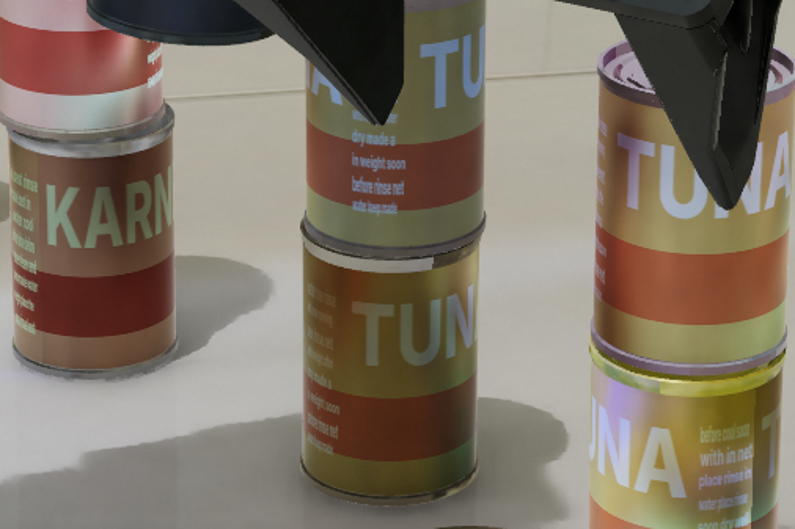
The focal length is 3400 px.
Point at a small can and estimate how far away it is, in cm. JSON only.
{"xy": [409, 322], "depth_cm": 98.3}
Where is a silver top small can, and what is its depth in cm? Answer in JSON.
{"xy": [74, 212], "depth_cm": 106.3}
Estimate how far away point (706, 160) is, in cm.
69.3
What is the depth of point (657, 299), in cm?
89.6
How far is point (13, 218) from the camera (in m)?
1.080
